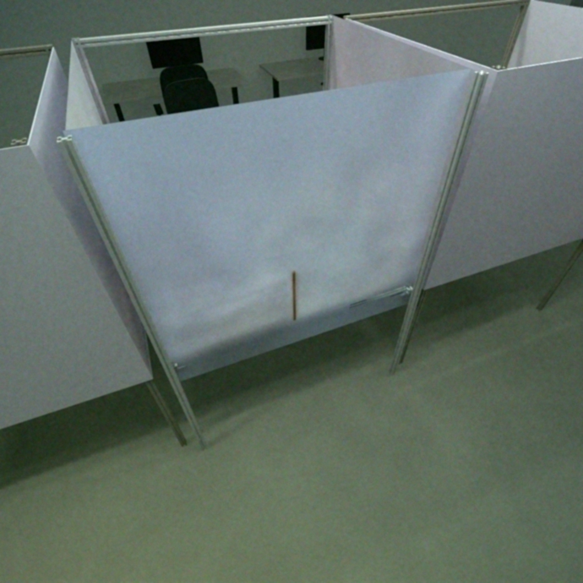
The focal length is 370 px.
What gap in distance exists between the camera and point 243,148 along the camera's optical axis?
1.041 meters

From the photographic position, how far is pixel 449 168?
4.393ft

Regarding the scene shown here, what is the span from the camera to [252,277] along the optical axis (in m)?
1.385

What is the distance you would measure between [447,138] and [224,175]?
0.814 metres

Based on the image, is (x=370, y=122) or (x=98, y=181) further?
(x=370, y=122)

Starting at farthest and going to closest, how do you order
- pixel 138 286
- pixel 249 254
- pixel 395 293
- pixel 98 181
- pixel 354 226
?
pixel 395 293 → pixel 354 226 → pixel 249 254 → pixel 138 286 → pixel 98 181

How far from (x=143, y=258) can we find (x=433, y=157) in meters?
1.072

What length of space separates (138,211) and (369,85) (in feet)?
2.491

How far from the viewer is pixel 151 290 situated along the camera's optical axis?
1244 mm

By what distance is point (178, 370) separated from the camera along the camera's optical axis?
1.578m

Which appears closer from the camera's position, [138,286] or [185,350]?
[138,286]

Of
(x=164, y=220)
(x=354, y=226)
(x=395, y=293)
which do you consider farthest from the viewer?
(x=395, y=293)

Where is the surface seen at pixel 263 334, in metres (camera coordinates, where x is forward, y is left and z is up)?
(1.640, 0.126, -0.192)

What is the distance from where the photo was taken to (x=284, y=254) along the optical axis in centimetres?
137.0

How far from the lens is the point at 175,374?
1.485 metres

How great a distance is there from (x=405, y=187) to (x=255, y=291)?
69.7 centimetres

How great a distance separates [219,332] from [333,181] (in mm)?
752

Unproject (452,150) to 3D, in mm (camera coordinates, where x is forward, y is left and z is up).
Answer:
(1323, -580, 510)

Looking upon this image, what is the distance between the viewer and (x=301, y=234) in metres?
1.338

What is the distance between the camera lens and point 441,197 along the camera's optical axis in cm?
142.9

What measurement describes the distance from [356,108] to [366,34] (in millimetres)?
808

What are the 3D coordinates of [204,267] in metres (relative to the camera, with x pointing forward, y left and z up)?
(1.266, 0.300, 0.084)

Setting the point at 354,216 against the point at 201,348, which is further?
the point at 201,348
